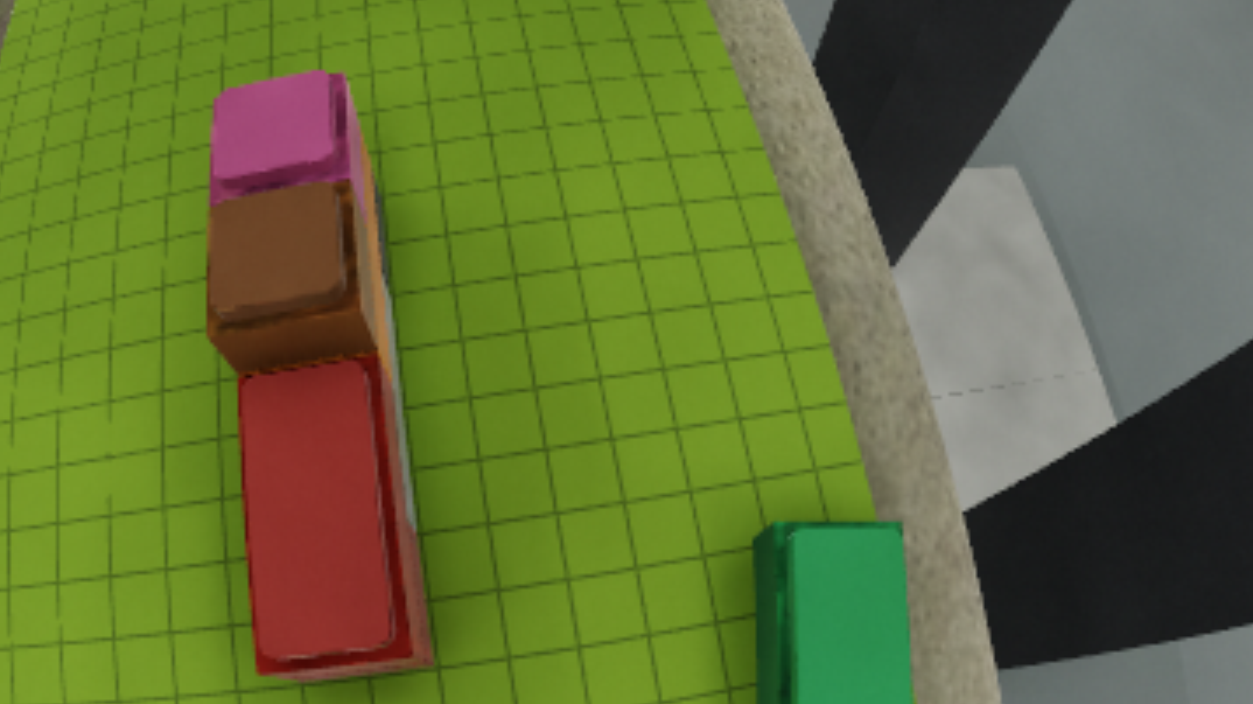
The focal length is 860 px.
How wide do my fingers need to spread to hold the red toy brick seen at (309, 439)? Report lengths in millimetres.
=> 33 mm.
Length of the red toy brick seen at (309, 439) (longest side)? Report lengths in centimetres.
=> 6 cm.
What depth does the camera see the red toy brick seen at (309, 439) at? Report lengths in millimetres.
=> 169 mm.
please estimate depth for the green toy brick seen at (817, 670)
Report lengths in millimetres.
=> 166 mm.
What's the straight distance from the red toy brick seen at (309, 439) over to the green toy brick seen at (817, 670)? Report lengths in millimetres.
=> 115 mm.
